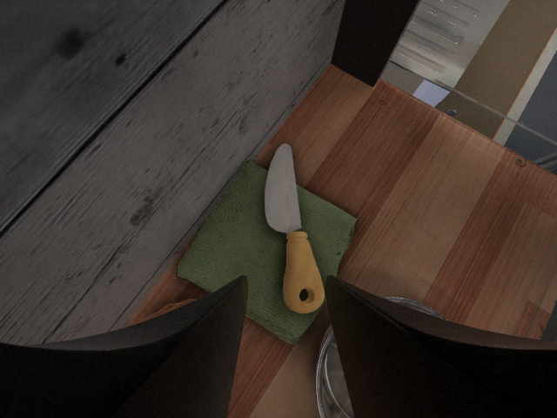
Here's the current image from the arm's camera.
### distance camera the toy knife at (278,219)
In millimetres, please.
Approx. 171 mm.

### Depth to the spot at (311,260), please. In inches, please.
Approx. 6.2 in.

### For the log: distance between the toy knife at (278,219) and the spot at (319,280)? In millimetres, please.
Approx. 51 mm.

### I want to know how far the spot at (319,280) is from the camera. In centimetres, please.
Approx. 15.5 cm.

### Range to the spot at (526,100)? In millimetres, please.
Approx. 294 mm.

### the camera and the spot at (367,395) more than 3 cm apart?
Yes.

